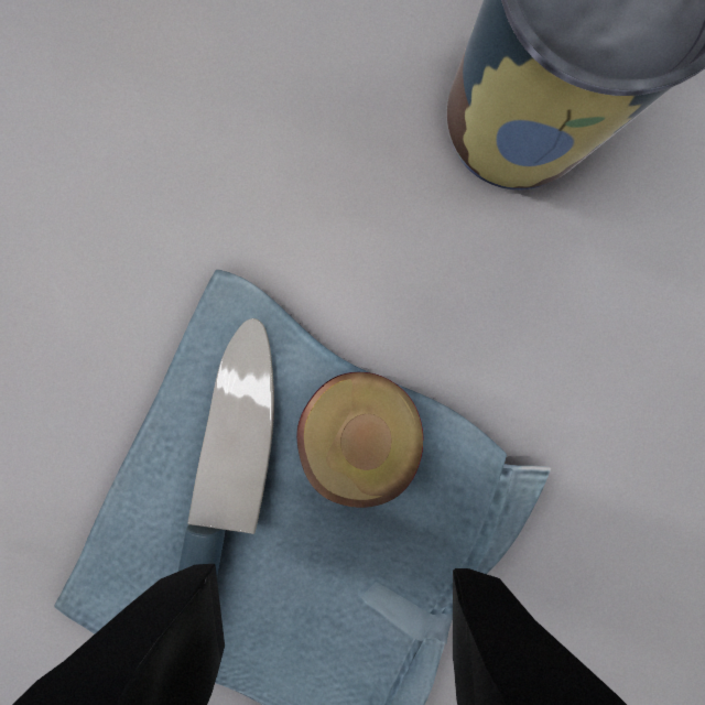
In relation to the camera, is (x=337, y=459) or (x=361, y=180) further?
(x=361, y=180)

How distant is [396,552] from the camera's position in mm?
127

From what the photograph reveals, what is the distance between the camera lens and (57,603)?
131 mm

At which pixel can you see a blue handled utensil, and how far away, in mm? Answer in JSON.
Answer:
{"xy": [223, 465], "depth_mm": 122}

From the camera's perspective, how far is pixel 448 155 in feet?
0.440

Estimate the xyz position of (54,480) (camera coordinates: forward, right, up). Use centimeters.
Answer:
(14.1, -13.3, -5.7)

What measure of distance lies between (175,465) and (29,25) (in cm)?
19.8

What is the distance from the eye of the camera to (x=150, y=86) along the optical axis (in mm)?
135

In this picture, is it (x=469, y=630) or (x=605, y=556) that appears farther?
(x=605, y=556)

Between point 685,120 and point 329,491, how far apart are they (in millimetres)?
207

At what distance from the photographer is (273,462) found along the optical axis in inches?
5.07

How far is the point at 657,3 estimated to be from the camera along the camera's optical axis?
8.6 centimetres

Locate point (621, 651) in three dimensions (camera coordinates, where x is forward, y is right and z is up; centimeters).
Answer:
(14.0, 12.0, -13.3)

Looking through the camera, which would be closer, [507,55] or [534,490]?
[507,55]

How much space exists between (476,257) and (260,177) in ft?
0.325

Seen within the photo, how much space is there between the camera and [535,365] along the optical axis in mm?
136

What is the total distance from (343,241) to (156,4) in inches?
5.03

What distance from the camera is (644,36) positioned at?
87 millimetres
